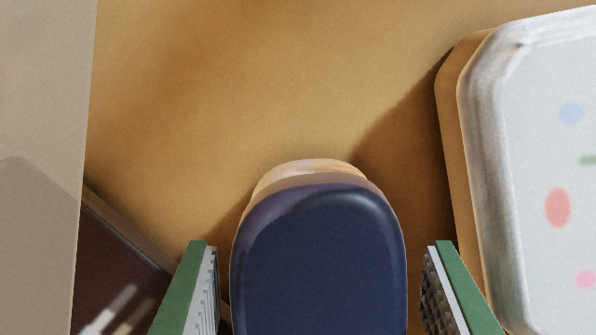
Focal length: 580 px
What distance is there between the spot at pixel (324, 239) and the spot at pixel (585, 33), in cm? Around 7.7 centimetres, point to point.
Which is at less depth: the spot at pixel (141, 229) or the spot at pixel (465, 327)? Should be the spot at pixel (465, 327).
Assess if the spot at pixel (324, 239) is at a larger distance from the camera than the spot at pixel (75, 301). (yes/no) no
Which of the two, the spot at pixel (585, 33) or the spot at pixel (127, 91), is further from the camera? The spot at pixel (127, 91) is farther.
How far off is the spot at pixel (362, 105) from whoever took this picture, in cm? 18.3 centimetres from the camera.
